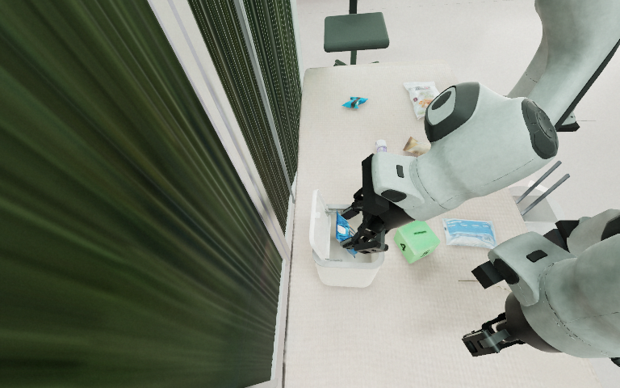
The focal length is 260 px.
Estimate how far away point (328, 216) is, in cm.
59.0
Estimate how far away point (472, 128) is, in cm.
30.4
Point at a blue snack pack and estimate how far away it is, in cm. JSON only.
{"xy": [346, 229], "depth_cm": 50.8}
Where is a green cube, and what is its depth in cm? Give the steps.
Position in the image: (409, 236)
Edges: (400, 249), (431, 229)
Size in pixels = √((431 − 400)² + (249 − 229)²) = 37 px
Physical size ≈ 9.1 cm
Distance = focal length × physical size / size in pixels = 260 × 9.1 / 37 = 63.9 cm
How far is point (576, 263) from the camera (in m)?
0.235
